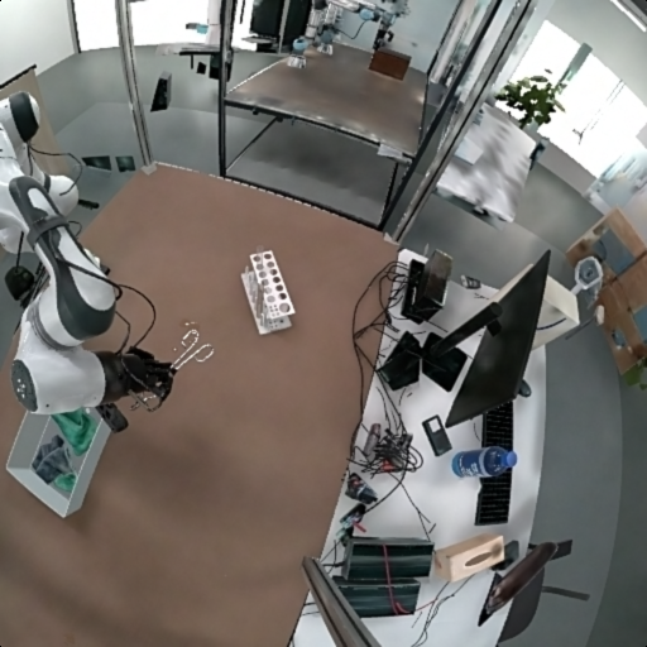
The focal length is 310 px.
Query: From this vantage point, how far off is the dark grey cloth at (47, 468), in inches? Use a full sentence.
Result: The dark grey cloth at (47, 468) is at a depth of 22.2 inches.
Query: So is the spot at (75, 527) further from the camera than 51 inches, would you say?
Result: no
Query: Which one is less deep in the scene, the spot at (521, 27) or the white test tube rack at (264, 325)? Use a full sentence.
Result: Measured from the camera, the closer of the spot at (521, 27) and the white test tube rack at (264, 325) is the spot at (521, 27).
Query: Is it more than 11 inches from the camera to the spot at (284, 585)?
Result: yes
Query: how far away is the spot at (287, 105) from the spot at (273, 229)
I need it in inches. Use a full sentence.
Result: From the spot at (273, 229) to the spot at (287, 105) it is 35.8 inches.
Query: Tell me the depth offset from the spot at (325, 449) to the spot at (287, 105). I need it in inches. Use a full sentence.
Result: Depth-wise, the spot at (287, 105) exceeds the spot at (325, 449) by 24.0 inches.
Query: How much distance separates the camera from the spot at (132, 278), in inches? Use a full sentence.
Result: The spot at (132, 278) appears at a camera distance of 35.8 inches.
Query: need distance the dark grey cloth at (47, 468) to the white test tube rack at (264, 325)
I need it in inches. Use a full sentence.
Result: The distance of the dark grey cloth at (47, 468) from the white test tube rack at (264, 325) is about 31.4 inches.
